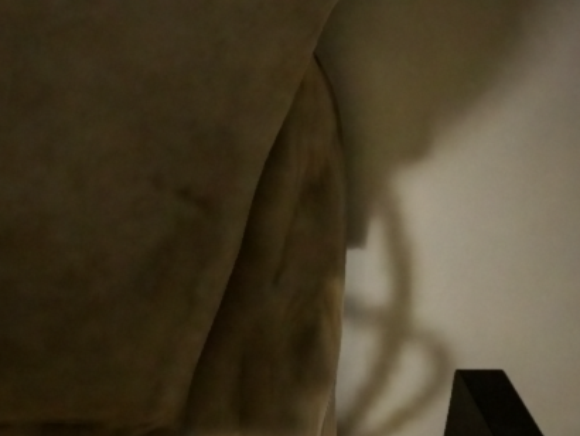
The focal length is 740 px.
To line up with the surface at (545, 183), the gripper must shift right.
The surface at (541, 364) lies to the gripper's right.
The remaining forward travel before the fingers are even with the surface at (545, 183) is 3.3 centimetres.
In the plane at right angles to the fingers, the tool must move to align with the surface at (217, 415) by 0.5 centimetres to the right and 1.6 centimetres down.
